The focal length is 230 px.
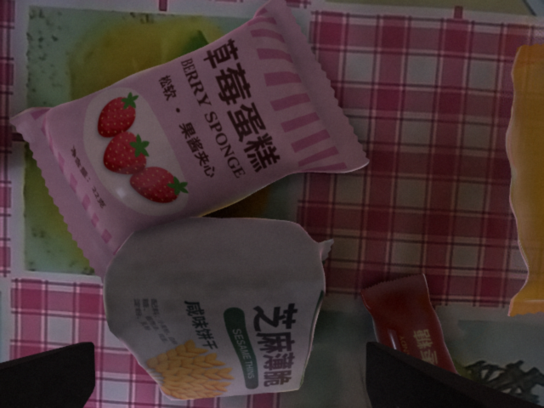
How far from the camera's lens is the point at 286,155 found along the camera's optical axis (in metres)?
0.07

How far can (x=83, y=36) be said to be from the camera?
3.85 inches

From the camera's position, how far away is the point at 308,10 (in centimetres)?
9.8

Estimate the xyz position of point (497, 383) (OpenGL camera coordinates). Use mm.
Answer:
(104, -83, -104)

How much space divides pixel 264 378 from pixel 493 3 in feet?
0.58

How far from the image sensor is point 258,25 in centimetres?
7.1

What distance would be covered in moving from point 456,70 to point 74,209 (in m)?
0.16

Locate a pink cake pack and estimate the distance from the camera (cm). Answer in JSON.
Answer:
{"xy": [258, 89], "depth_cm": 6.4}

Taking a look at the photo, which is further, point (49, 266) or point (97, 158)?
point (49, 266)

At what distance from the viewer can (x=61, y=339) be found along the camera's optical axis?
0.339 feet

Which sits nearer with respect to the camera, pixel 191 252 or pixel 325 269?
pixel 191 252

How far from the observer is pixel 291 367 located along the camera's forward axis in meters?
0.07

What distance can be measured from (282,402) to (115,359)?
0.08m

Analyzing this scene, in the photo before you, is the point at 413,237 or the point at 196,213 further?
the point at 413,237

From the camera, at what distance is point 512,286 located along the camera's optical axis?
10.3cm

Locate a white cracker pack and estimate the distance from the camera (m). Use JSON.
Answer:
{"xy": [248, 276], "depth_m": 0.051}

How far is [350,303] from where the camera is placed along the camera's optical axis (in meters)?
0.10

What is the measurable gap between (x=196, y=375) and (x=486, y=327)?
0.415 ft

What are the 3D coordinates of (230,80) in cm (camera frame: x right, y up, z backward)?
(-1.1, 3.4, -6.2)
